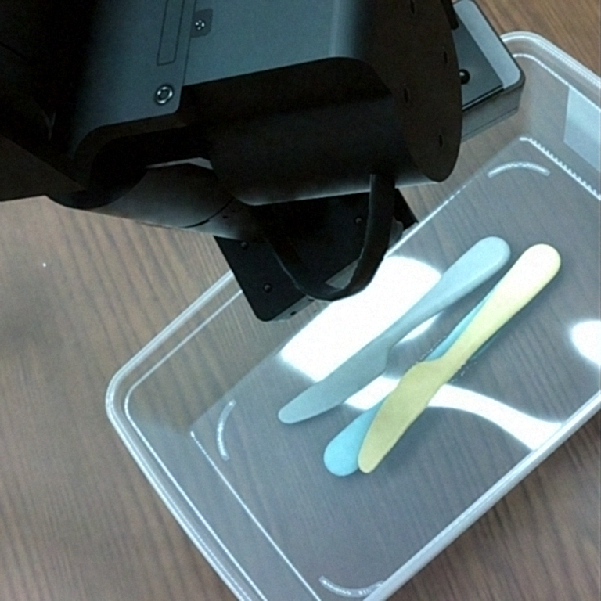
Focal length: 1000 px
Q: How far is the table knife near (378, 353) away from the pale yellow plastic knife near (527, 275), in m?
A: Approximately 0.099 m
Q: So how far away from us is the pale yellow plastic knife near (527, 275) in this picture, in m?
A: Approximately 0.587 m
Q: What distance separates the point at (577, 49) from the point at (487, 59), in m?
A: Approximately 0.323 m
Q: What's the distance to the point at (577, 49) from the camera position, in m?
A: Approximately 0.641 m
